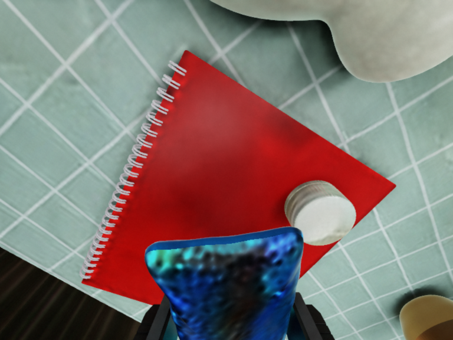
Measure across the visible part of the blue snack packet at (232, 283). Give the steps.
Real size ≈ 5.4 cm
Endpoints: (156, 283), (297, 283)
Size in the image = 297 - 156 = 141 px
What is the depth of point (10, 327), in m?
0.361
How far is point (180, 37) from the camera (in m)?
0.111
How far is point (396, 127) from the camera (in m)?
0.136
